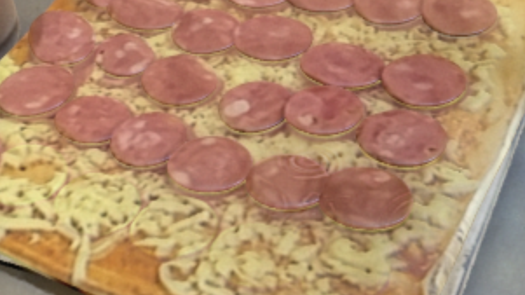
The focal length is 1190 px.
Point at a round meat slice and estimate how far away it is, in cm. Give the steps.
Position in the image: (234, 166)
Edge pixels: (167, 164), (252, 164)
Apparent size = 252 − 167 = 85 px
Actual size ≈ 3.6 cm
Distance from the camera = focal length × actual size / apparent size = 1190 × 3.6 / 85 = 50.4 cm
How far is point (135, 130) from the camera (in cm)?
52.3
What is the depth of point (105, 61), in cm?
56.3
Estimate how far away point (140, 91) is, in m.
0.551
